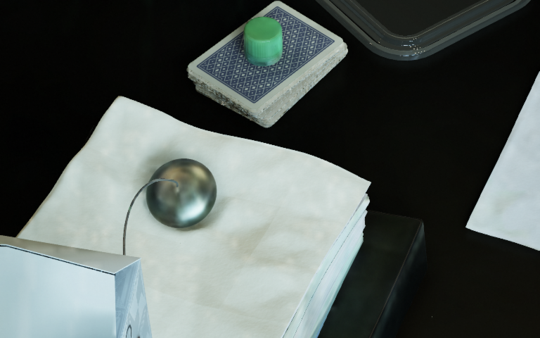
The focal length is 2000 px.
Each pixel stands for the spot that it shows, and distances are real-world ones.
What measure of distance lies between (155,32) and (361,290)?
0.296m

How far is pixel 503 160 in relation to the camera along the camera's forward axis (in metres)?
1.271

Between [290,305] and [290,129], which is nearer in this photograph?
[290,305]

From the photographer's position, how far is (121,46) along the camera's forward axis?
1356 millimetres

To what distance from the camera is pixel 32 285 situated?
821 millimetres

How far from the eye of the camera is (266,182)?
1139 millimetres

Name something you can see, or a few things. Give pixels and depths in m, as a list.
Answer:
- playing card (298, 57): 1.322 m

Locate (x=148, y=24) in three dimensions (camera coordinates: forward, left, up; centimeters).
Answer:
(137.1, 8.3, 9.9)

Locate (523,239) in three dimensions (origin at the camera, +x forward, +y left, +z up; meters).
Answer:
(1.226, -0.155, -0.043)

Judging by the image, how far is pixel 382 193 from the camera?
1.258 meters

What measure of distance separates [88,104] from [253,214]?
23.1 cm

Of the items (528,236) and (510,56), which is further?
(510,56)

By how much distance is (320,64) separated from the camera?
1320mm

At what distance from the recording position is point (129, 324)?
829mm

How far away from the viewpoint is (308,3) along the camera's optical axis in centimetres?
138.2

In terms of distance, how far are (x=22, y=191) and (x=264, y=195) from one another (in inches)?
7.90

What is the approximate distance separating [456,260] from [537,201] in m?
0.070

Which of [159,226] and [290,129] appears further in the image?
[290,129]
